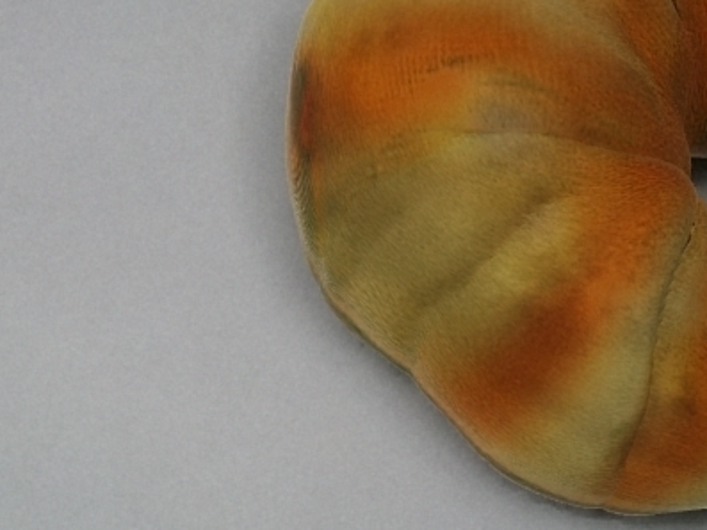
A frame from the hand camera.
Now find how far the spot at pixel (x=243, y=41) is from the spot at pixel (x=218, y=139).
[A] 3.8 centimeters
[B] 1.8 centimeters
B
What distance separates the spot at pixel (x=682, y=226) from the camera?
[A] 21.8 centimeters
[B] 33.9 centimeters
A
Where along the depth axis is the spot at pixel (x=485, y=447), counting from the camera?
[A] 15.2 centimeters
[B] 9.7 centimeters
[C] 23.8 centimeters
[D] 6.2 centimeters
C
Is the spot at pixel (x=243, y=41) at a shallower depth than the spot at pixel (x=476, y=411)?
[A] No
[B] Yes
A
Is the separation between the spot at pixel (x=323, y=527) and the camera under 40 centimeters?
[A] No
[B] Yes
B
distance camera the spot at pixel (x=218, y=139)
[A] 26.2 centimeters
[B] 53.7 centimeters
A
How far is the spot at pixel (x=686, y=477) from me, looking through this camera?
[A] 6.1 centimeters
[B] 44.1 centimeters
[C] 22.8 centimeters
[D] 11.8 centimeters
C
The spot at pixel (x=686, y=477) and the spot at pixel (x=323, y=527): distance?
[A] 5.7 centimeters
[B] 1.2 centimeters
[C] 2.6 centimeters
A
